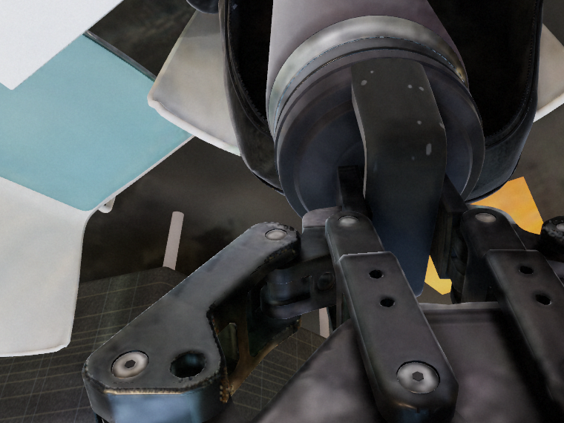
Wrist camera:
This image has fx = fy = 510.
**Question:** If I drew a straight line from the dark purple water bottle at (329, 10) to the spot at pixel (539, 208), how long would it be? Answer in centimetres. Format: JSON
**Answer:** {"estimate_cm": 192.4}

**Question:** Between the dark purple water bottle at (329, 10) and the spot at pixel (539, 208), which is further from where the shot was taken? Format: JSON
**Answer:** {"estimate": "spot at pixel (539, 208)"}

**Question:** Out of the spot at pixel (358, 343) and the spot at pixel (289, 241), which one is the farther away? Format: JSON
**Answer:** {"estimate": "spot at pixel (289, 241)"}

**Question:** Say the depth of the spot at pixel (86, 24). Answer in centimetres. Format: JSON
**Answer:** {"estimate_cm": 51.2}

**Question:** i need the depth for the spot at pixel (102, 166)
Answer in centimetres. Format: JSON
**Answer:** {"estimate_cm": 105.7}

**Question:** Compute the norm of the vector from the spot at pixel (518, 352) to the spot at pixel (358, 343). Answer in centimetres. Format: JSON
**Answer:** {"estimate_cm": 2.8}

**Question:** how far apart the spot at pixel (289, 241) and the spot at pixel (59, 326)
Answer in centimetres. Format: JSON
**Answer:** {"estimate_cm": 102.3}

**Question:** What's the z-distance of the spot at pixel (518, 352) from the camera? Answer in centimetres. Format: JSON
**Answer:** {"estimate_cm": 8.6}

